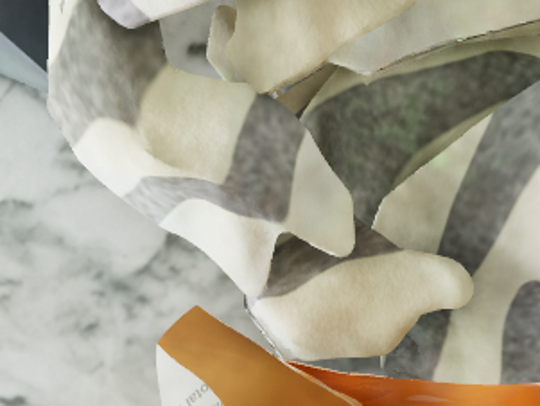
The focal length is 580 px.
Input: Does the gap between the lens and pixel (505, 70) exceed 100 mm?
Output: yes
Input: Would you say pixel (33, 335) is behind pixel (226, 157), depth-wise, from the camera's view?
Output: yes
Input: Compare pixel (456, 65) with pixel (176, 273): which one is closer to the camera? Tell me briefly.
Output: Looking at pixel (456, 65) and pixel (176, 273), what sits nearer the lens is pixel (456, 65).
